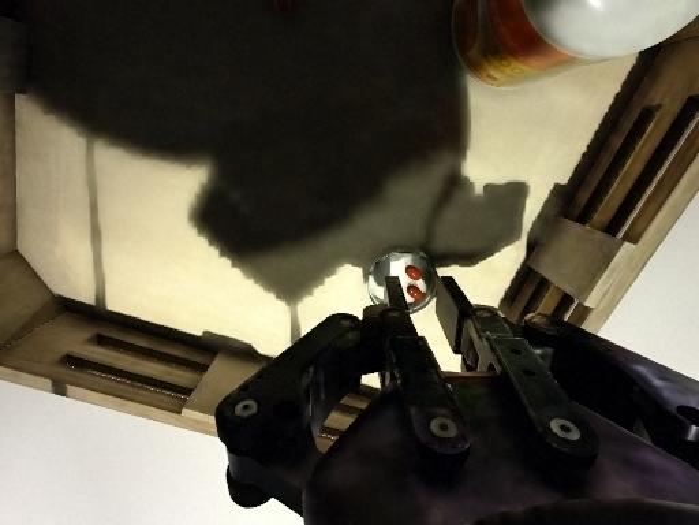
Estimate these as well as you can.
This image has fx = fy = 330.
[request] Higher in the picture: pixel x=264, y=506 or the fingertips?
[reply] The fingertips.
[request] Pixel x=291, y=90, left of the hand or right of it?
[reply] Left.
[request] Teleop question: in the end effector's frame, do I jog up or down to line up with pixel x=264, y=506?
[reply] Down.
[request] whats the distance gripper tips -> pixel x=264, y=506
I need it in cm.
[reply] 22.6 cm.
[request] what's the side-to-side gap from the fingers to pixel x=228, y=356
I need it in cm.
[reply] 11.0 cm left.
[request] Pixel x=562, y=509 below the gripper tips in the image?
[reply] Yes.
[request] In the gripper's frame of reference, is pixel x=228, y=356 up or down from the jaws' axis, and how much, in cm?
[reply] 5.1 cm down.
